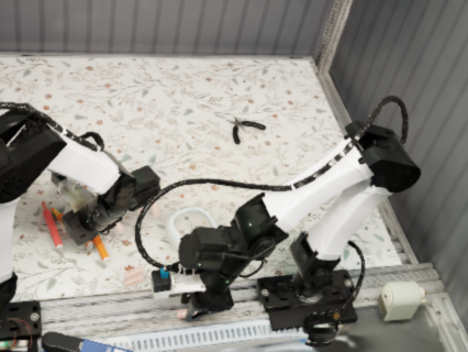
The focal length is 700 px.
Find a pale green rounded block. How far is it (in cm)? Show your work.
Location: (404, 304)
Edge pixels: (378, 302), (422, 298)
Size in the image = √((422 − 378)² + (302 − 298)²) = 44 px
Real size ≈ 9.3 cm
Distance = focal length × real size ÷ size in the image = 700 × 9.3 ÷ 44 = 148.0 cm
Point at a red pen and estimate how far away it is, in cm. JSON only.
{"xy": [59, 245], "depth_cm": 135.2}
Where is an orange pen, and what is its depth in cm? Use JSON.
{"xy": [97, 242], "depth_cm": 137.6}
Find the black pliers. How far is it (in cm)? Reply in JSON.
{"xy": [236, 139], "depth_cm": 166.5}
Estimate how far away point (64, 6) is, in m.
1.704
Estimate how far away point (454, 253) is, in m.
1.445
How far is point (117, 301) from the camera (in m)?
1.320
